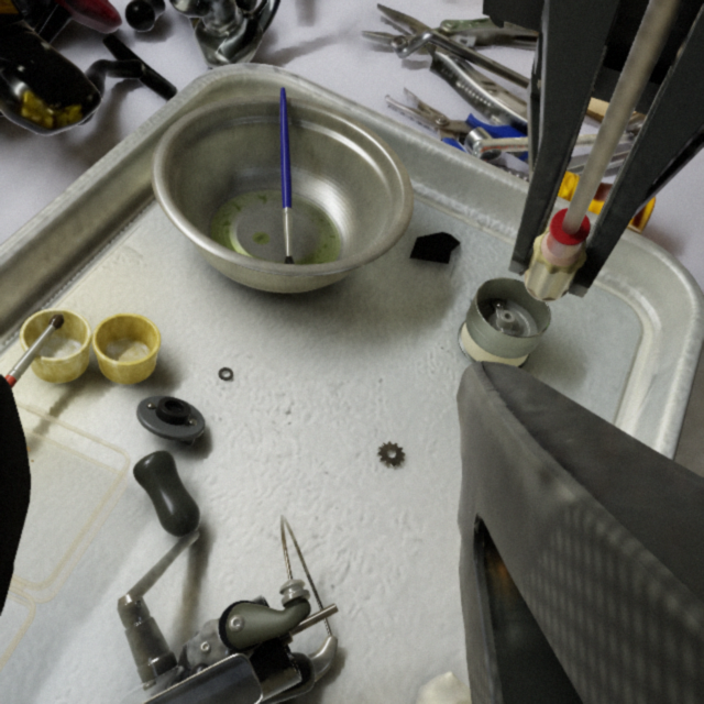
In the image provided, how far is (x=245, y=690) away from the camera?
0.725 ft

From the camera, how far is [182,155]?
43.5 cm

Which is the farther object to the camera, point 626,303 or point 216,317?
point 626,303

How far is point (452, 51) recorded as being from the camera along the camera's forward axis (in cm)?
57.5

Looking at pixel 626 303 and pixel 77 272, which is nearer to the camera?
pixel 77 272

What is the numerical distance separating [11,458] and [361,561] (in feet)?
0.952

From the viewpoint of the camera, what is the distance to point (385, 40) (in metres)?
0.589

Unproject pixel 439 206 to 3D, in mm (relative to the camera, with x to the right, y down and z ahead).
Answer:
(53, -89, 504)

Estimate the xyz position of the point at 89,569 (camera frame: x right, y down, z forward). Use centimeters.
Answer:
(-10.4, 8.7, 33.0)

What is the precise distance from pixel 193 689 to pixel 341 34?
1.631ft

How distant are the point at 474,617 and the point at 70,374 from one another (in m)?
0.335

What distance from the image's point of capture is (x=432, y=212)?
49.8 centimetres

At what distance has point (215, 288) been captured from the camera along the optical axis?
430 millimetres

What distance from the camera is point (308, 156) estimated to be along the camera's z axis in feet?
1.571

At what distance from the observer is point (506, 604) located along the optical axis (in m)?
0.066

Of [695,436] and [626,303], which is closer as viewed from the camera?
[695,436]

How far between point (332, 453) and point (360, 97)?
0.280 metres
